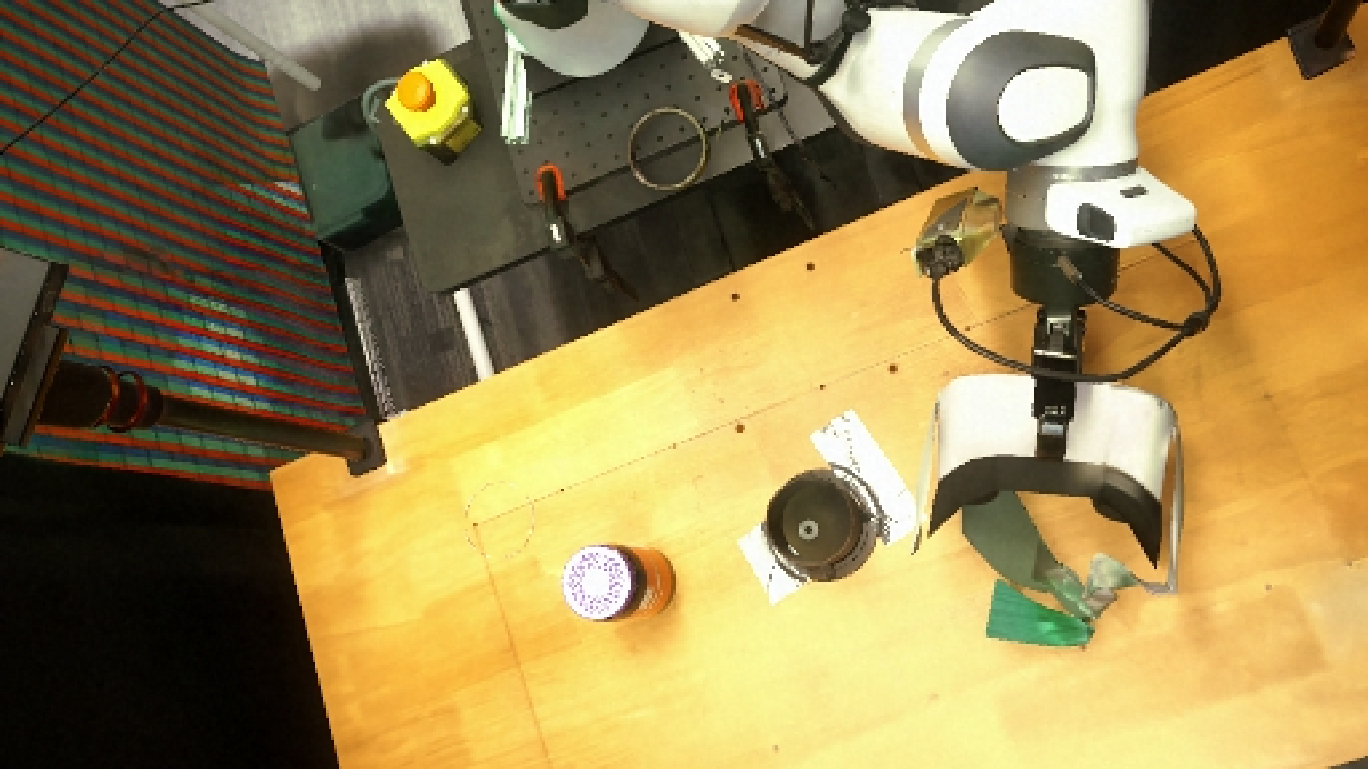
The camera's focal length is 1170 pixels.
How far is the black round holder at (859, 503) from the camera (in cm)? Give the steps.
Actual size ≈ 16.4 cm
Opposite edges: (748, 563), (889, 464)
Apparent size = √((889 − 748)² + (563 − 464)²) = 172 px
Distance = focal length × actual size ÷ apparent size = 1170 × 16.4 ÷ 172 = 111.6 cm
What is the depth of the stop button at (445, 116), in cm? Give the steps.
Actual size ≈ 10.2 cm
Opposite edges: (403, 77), (472, 140)
Apparent size = √((472 − 403)² + (140 − 77)²) = 93 px
Distance = focal length × actual size ÷ apparent size = 1170 × 10.2 ÷ 93 = 128.3 cm
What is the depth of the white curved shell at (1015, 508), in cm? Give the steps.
Actual size ≈ 19.6 cm
Opposite edges: (916, 500), (1183, 522)
Apparent size = √((1183 − 916)² + (522 − 500)²) = 268 px
Distance = focal length × actual size ÷ apparent size = 1170 × 19.6 ÷ 268 = 85.6 cm
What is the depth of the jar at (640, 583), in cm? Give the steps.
Actual size ≈ 6.8 cm
Opposite edges: (639, 619), (642, 545)
Apparent size = √((642 − 639)² + (619 − 545)²) = 74 px
Distance = focal length × actual size ÷ apparent size = 1170 × 6.8 ÷ 74 = 107.5 cm
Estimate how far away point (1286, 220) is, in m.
1.026
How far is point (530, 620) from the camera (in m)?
1.178
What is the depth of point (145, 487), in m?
1.362
